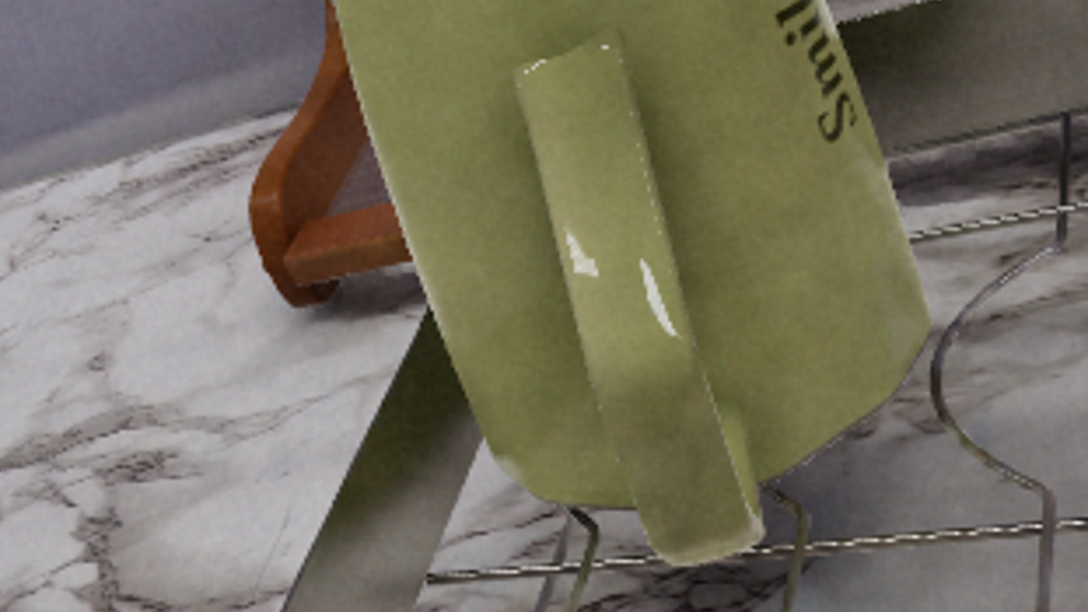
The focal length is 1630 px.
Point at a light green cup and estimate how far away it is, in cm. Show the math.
Position in the image: (509, 68)
Opposite edges: (403, 224), (846, 58)
Span in pixels = √((846 - 403)² + (224 - 58)²) = 473 px
Physical span ≈ 7.3 cm
Depth = focal length × physical span / span in pixels = 1630 × 7.3 / 473 = 25.2 cm
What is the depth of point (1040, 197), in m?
0.39
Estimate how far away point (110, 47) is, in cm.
70.3
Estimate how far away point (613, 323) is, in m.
0.23
